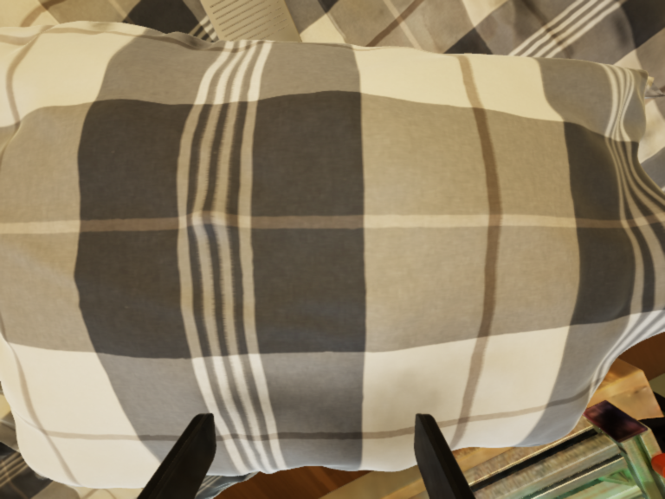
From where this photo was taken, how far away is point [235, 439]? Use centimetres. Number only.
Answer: 14.0
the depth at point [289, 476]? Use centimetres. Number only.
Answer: 120.0
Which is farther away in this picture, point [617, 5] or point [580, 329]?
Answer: point [617, 5]
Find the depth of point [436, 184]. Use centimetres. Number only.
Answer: 10.8
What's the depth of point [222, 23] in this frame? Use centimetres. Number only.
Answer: 27.3
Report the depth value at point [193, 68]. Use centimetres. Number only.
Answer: 13.1
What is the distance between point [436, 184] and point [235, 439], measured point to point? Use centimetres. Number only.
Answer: 21.5
